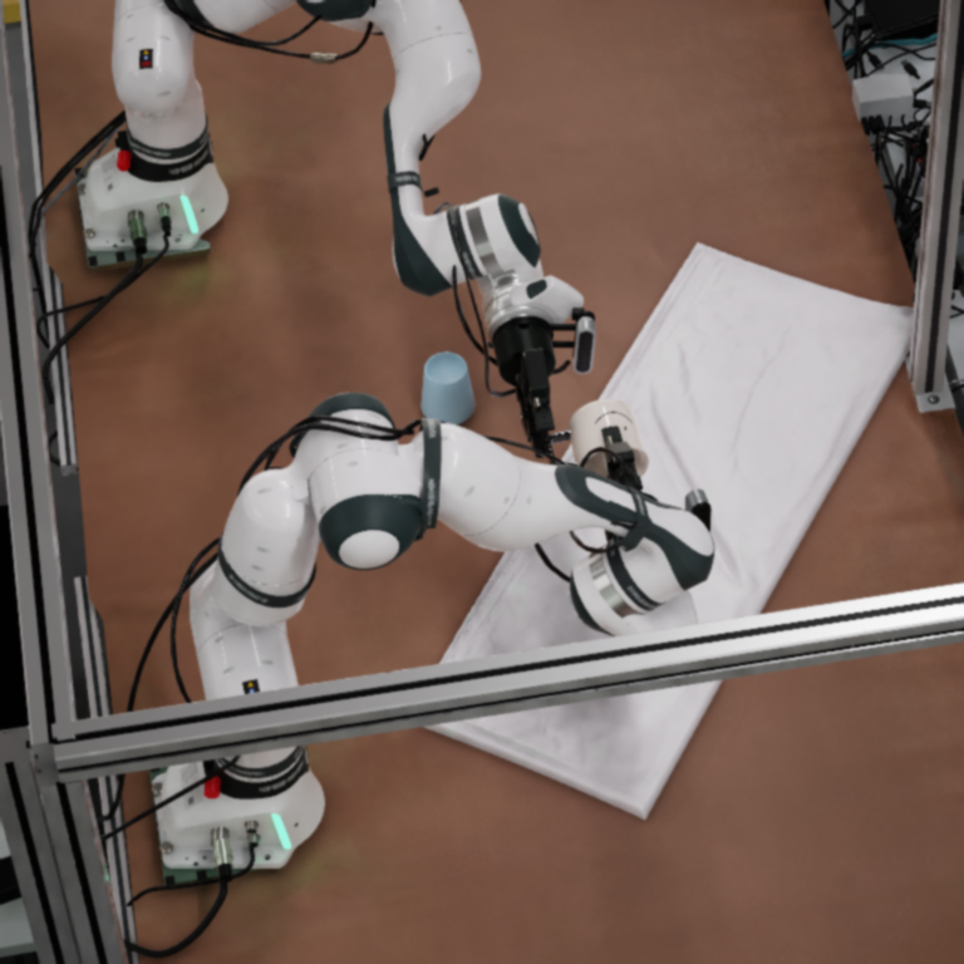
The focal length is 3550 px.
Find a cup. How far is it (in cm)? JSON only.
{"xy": [439, 402], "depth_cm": 484.9}
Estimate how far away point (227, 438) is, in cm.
488.3
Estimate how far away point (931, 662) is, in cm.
460.6
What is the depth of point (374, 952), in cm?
437.0
